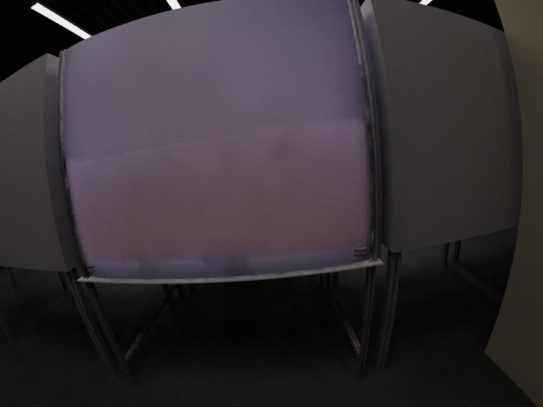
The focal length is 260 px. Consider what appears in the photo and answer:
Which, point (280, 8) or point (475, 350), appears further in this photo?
point (475, 350)

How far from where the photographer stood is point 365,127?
82.1 cm

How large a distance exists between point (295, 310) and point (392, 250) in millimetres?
1090

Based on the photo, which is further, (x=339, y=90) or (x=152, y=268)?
(x=152, y=268)

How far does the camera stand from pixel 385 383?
0.964 metres

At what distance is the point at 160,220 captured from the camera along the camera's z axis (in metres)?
0.850

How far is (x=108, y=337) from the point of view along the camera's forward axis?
0.954 meters

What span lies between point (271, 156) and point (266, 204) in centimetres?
15.9

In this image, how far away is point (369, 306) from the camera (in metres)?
0.947

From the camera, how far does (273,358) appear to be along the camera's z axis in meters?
1.281

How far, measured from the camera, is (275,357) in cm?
128.9

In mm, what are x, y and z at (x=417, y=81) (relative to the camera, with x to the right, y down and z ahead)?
(538, -452, 774)

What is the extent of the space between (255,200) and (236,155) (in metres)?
0.162

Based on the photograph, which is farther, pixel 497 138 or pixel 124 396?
pixel 124 396

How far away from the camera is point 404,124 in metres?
0.804

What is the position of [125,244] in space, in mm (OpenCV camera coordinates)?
(-552, 154, 863)

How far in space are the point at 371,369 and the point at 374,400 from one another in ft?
0.721

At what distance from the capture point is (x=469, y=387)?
0.754 meters

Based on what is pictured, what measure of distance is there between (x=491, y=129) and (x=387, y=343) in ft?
3.572

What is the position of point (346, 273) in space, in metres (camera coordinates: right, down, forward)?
(0.683, 0.644, 2.239)

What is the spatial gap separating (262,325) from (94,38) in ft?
6.089
